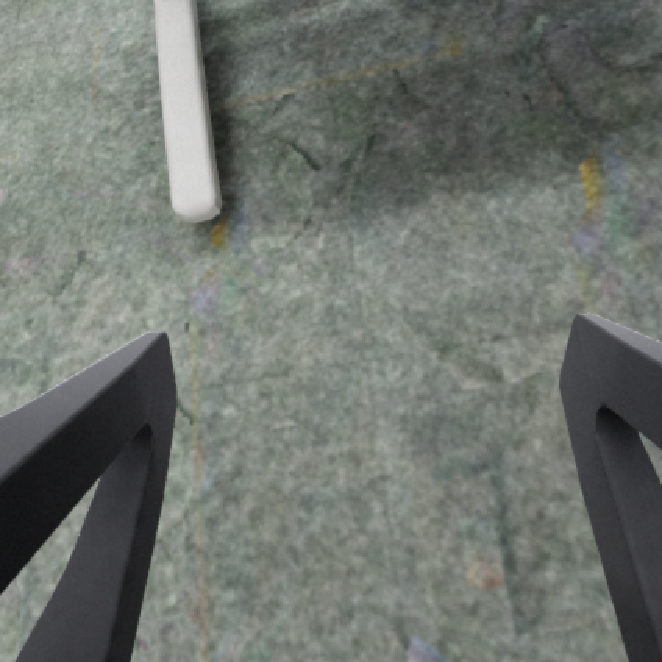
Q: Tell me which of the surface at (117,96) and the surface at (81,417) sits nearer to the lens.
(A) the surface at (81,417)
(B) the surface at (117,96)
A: A
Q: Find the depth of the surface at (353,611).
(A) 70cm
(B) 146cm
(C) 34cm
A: A
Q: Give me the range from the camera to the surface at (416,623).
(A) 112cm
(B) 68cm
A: B
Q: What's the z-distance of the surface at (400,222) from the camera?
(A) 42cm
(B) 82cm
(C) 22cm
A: B
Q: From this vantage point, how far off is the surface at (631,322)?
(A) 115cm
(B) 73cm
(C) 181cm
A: B
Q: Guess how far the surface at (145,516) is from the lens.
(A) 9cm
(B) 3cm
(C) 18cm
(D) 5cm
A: A
